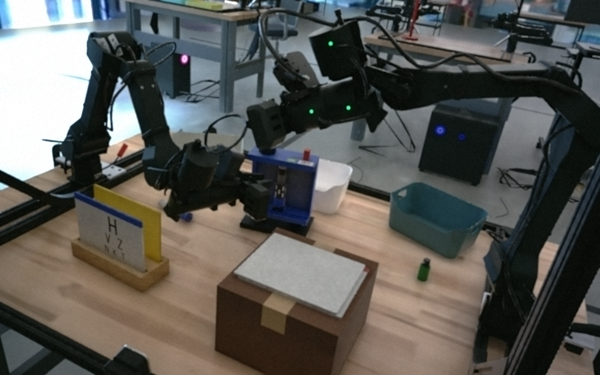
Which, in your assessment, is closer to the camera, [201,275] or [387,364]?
[387,364]

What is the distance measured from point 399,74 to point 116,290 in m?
0.587

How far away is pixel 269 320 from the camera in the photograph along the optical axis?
62.9 cm

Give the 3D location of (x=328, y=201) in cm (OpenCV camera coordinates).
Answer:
(6.7, 3.2, 108.8)

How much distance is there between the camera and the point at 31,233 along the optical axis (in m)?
0.918

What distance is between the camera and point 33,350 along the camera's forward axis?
67.96 inches

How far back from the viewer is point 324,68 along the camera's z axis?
1.976ft

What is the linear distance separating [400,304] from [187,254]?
41.9 cm

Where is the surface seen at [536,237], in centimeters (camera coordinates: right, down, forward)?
(34.7, 7.3, 67.9)

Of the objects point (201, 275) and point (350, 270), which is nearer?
point (350, 270)

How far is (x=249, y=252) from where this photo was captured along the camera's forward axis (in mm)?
941

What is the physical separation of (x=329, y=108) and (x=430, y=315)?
43.8 cm

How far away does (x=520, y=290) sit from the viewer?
0.695m

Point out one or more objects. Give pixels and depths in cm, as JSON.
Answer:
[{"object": "teal bin", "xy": [429, 210], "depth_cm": 112.9}, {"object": "rack", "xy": [106, 267], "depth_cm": 82.5}, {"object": "chart", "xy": [103, 233], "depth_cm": 81.7}, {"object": "white rectangular panel", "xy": [299, 272], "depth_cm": 68.2}]

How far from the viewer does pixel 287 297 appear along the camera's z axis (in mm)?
639

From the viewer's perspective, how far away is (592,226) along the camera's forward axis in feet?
0.990

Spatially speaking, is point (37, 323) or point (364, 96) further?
point (37, 323)

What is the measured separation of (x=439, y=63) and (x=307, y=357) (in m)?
0.425
